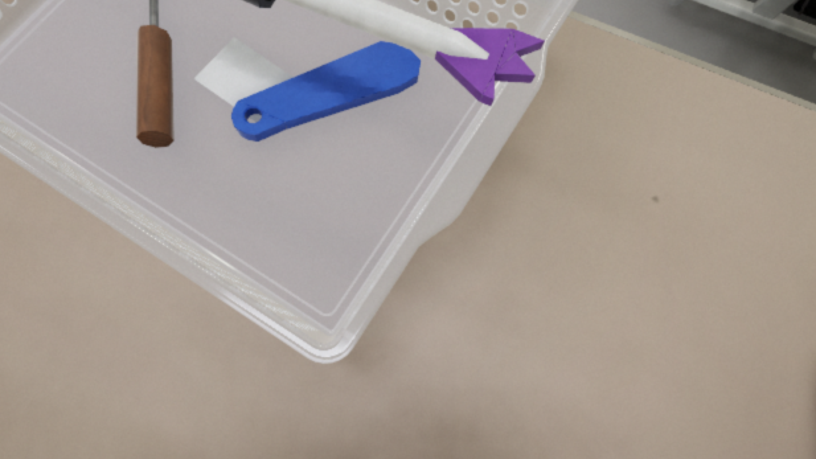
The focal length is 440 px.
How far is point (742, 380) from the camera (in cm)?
22.5
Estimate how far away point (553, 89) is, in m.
0.26
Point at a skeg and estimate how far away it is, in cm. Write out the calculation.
Position in the image: (370, 78)
Edges: (232, 121), (417, 57)
Apparent size = √((417 - 232)² + (121 - 57)²) = 196 px
Real size ≈ 11.2 cm
Distance from the camera = focal length × real size / apparent size = 440 × 11.2 / 196 = 25.1 cm
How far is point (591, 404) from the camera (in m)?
0.22
